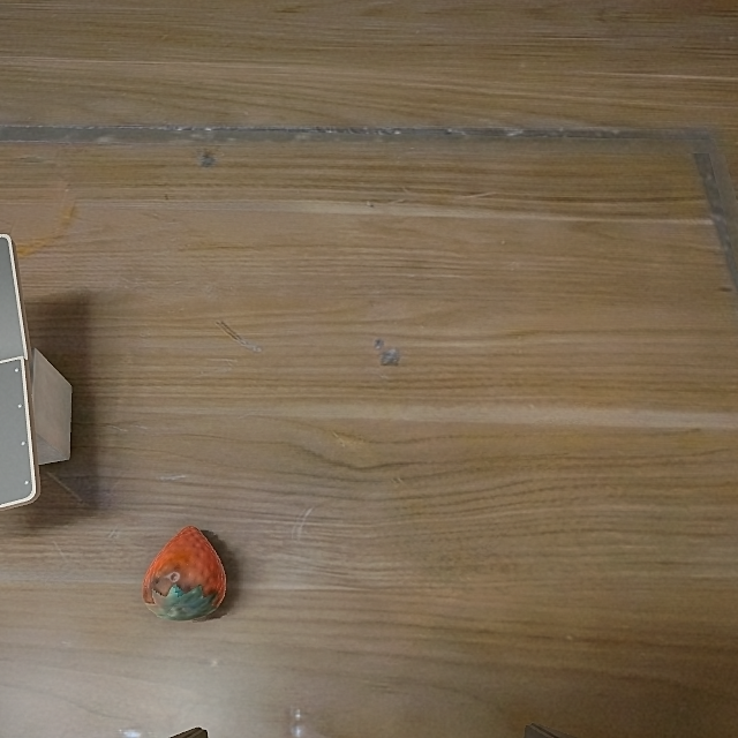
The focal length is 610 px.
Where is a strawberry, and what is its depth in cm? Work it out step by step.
Position in the image: (165, 590)
Endpoints: (158, 554), (214, 610)
Apparent span = √((214 - 158)² + (610 - 554)²) = 79 px
Physical span ≈ 4.2 cm
Depth = focal length × physical span / apparent span = 610 × 4.2 / 79 = 32.4 cm
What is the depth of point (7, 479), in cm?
31.9
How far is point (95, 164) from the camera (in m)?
0.502
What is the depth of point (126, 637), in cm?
33.7
